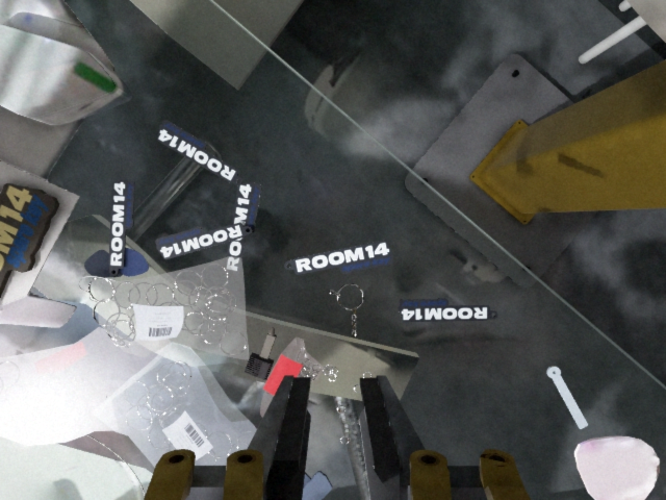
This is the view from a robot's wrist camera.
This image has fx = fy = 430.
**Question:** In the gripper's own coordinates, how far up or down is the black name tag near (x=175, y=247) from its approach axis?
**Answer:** About 0.057 metres up.

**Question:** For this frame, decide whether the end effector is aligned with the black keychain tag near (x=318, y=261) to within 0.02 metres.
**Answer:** no

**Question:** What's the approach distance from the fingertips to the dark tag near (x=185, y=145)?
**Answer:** Close to 0.206 metres.

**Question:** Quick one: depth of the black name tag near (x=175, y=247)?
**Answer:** About 0.392 metres from the camera.

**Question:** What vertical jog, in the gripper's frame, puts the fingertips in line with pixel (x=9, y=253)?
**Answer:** The up/down offset of pixel (x=9, y=253) from the tool axis, in the gripper frame, is 0.051 metres up.

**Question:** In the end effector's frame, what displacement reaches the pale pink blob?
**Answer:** Should be 0.279 metres right, 0.157 metres down and 0.205 metres forward.

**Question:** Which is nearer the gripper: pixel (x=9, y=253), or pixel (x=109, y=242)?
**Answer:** Looks like pixel (x=109, y=242).

